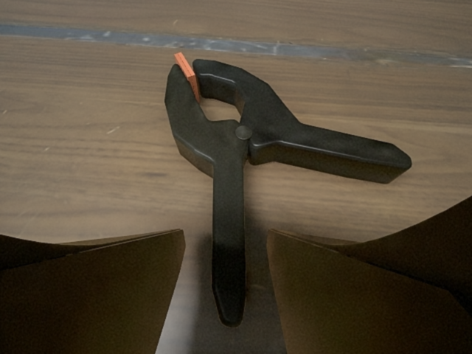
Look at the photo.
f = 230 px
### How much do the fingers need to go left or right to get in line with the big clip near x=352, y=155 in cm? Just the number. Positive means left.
-6.8

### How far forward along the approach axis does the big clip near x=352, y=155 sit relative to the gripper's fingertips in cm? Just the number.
3.4

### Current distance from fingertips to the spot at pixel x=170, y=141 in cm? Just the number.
8.0

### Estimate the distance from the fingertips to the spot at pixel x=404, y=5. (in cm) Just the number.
30.1

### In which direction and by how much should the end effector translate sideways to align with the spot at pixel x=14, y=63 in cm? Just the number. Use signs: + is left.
17.9

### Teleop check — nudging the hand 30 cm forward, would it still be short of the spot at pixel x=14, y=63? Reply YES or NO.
NO

